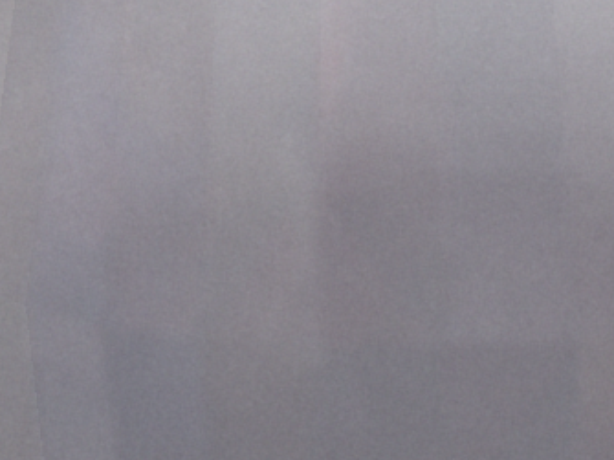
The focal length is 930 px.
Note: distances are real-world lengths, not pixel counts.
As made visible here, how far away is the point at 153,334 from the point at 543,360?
0.014 meters

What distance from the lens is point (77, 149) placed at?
0.037m

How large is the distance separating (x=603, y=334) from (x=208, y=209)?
1.4cm

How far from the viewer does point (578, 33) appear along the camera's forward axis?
0.030m

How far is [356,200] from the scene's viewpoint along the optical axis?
0.031 metres

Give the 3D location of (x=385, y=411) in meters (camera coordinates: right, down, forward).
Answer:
(0.003, 0.006, 0.032)

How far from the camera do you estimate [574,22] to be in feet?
0.100

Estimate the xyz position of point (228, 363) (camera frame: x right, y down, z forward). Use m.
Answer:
(-0.003, 0.005, 0.033)

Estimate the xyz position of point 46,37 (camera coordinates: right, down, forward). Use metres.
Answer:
(-0.010, -0.008, 0.038)

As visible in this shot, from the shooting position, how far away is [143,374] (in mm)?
35

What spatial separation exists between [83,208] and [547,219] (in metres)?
0.017

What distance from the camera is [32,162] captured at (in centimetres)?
3.9

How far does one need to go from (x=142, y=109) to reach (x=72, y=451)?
0.014m

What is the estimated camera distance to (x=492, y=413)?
0.031m

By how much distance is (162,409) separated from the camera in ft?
0.115

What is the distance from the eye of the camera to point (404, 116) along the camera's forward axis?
31mm

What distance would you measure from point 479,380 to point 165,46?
16 millimetres
